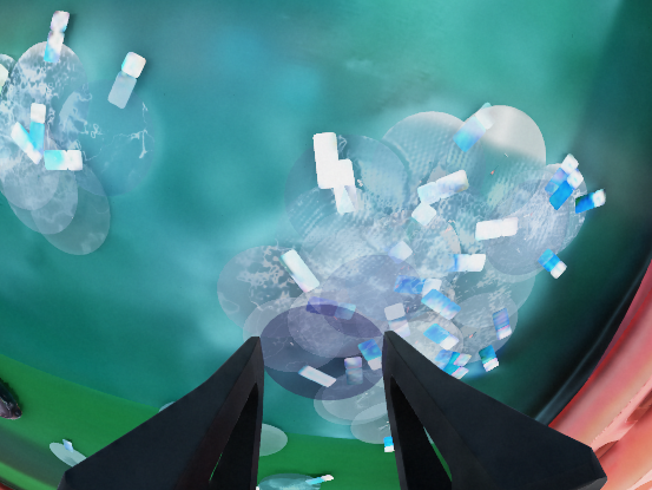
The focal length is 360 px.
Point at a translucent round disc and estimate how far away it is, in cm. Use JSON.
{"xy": [303, 355], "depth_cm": 10.9}
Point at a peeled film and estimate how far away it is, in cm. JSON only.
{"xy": [40, 65], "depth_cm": 9.7}
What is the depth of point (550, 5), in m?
0.097
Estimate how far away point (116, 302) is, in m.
0.146
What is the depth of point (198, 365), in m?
0.163
